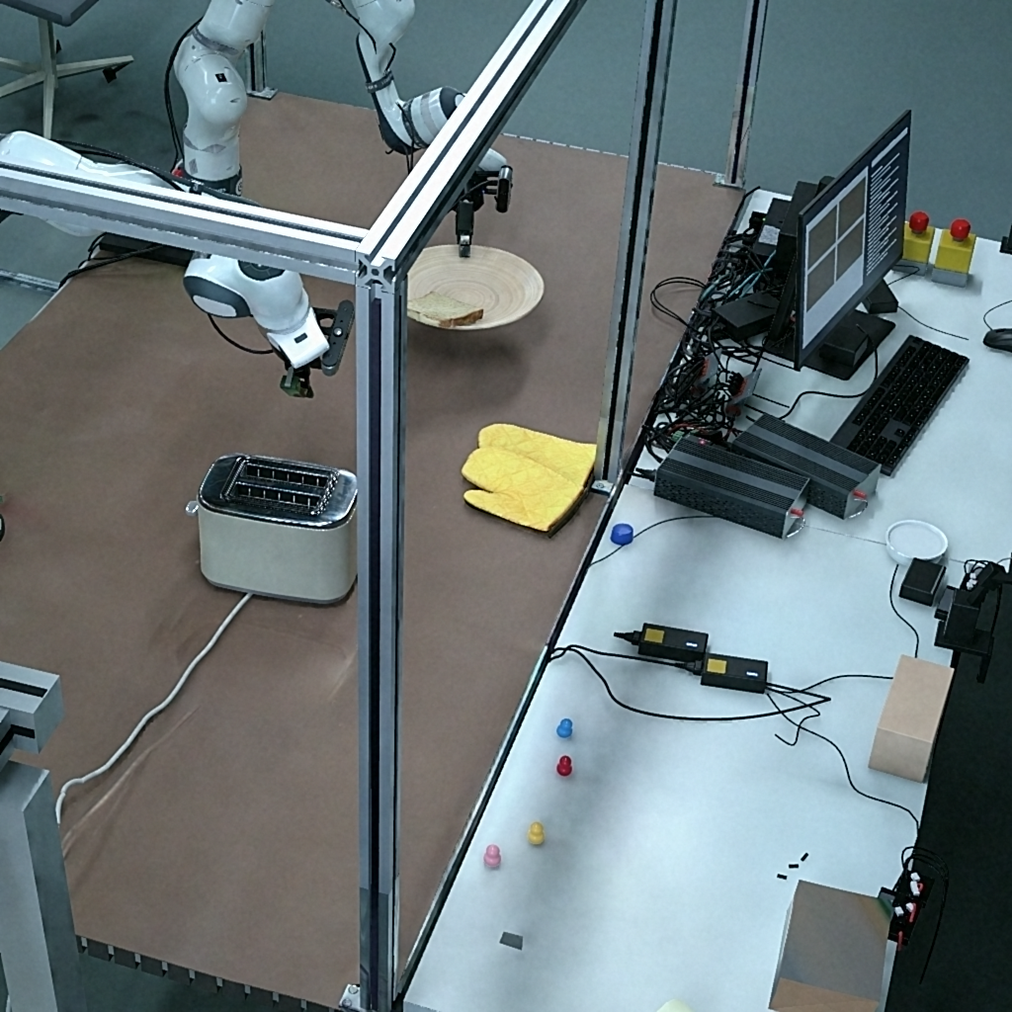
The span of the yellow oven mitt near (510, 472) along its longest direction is 0.22m.
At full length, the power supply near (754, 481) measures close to 0.27m.
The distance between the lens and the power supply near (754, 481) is 3.46m.
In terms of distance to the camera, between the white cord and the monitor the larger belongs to the monitor.
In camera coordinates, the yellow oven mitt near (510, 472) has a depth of 3.47m.
